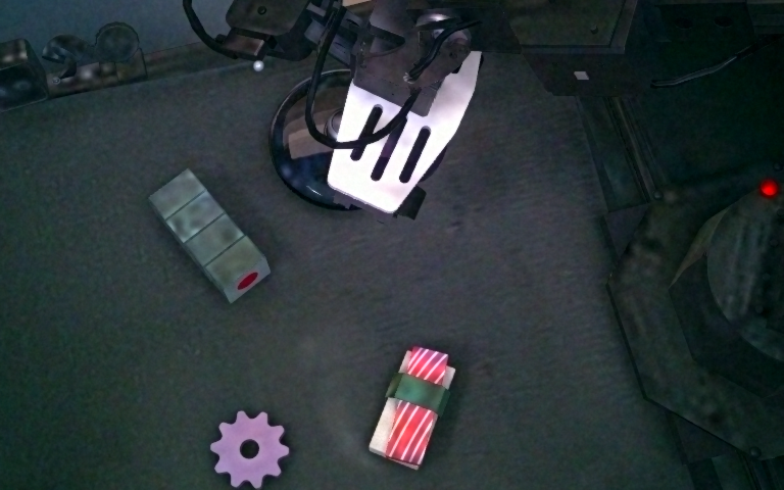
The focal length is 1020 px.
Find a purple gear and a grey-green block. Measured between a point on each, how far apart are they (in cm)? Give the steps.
Purple gear: at (261, 460), depth ≈ 69.9 cm
Grey-green block: at (177, 199), depth ≈ 73.0 cm
Gap across the image ≈ 19.1 cm
Depth gap = 73.0 - 69.9 = 3.1 cm
Straight-line distance = sqrt(gap across the image^2 + depth gap^2) = sqrt(19.1^2 + 3.1^2) = 19.3 cm
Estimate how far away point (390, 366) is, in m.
0.73
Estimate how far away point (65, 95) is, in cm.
79.7
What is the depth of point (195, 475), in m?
0.70
